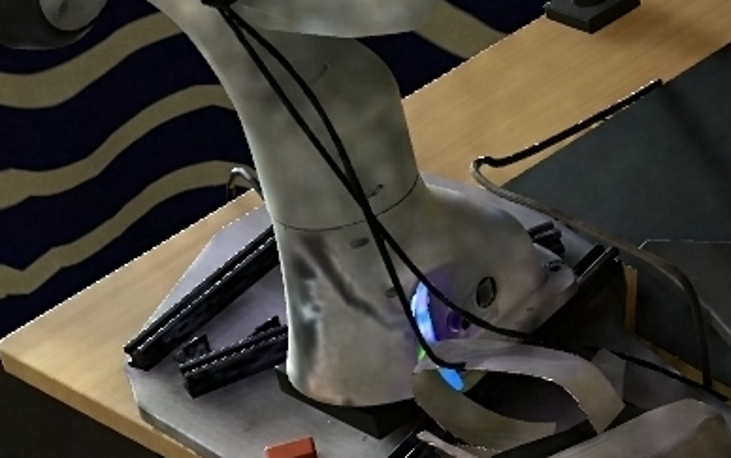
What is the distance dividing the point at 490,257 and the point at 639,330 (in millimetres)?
136

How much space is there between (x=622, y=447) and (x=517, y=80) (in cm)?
70.2

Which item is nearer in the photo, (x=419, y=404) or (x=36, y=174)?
(x=419, y=404)

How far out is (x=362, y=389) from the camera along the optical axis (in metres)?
2.621

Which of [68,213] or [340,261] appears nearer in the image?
[340,261]

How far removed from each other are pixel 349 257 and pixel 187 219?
101.2 centimetres

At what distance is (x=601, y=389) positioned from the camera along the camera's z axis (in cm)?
246.5

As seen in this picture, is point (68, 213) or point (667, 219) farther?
point (68, 213)

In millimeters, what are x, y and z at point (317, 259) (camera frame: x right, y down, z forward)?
(-34, 21, 2587)

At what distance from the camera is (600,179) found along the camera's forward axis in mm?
2903

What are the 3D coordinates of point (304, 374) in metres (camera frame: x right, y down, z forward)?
(-0.044, 0.104, 2.647)

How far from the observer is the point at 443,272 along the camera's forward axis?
261.1cm

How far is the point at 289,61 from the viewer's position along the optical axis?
254.8 cm

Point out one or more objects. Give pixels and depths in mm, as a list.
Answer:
- cord (530,151): 2801 mm

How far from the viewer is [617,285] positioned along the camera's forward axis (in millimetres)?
2743

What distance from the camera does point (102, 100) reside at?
11.391 ft

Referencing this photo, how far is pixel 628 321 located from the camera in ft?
8.934

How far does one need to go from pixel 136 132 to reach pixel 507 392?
941 mm
